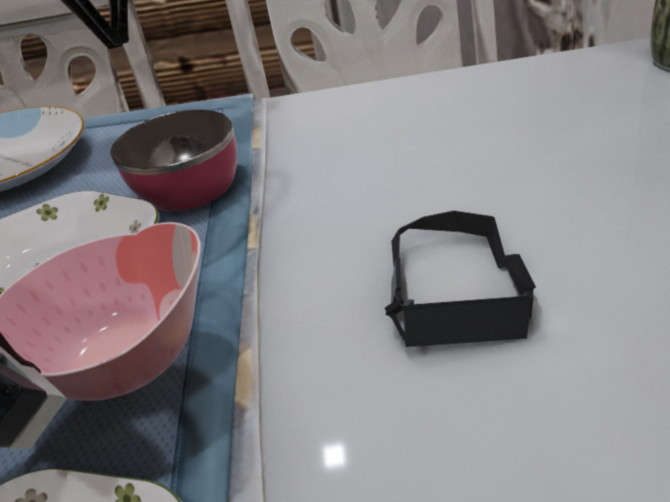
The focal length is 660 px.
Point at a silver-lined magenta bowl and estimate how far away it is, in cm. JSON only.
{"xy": [172, 146], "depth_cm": 70.7}
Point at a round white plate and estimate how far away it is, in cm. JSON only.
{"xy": [1, 145], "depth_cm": 81.3}
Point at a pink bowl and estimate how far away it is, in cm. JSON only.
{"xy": [114, 326], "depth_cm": 48.4}
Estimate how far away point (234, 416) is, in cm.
45.5
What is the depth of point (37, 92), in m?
0.947
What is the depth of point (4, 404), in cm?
28.2
